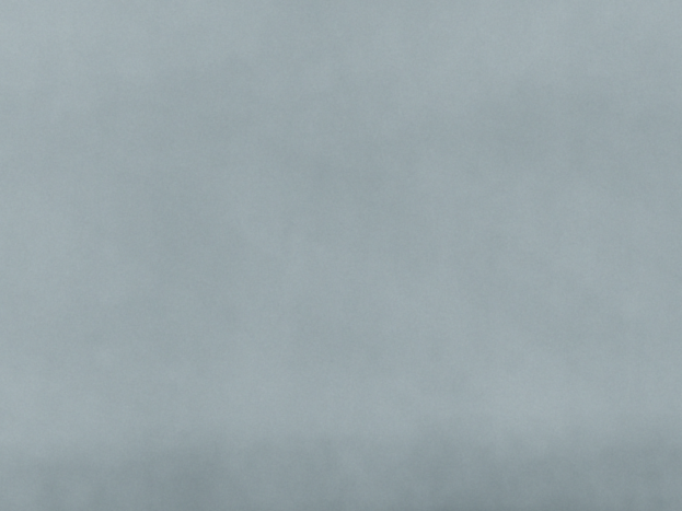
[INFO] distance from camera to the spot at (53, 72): 122 millimetres.
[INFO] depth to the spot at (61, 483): 132 millimetres.
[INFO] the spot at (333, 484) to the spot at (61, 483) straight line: 26 millimetres.
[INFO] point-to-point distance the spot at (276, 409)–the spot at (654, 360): 36 millimetres.
